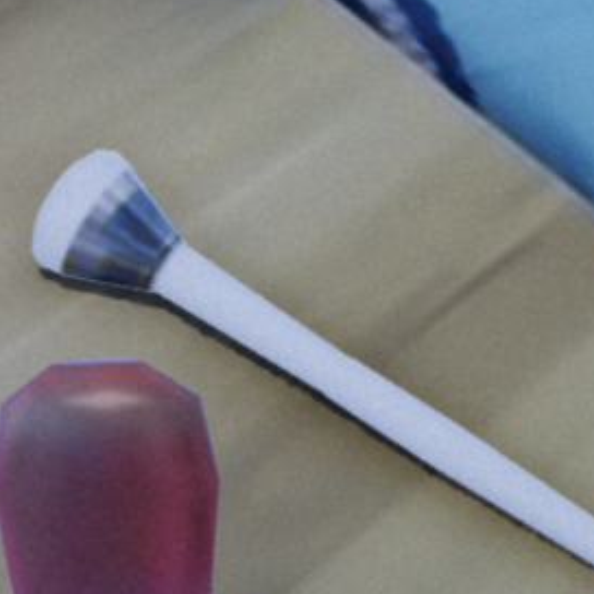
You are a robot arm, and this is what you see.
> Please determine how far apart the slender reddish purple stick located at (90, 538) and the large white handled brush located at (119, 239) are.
Approximately 26.1 centimetres.
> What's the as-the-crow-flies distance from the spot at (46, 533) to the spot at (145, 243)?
About 26.2 centimetres.
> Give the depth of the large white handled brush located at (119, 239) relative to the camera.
Its depth is about 38.0 centimetres.
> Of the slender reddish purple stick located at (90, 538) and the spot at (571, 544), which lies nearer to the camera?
It's the slender reddish purple stick located at (90, 538).
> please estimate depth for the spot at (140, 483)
12.1 centimetres or so.
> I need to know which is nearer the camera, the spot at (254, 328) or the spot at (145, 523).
The spot at (145, 523) is nearer.
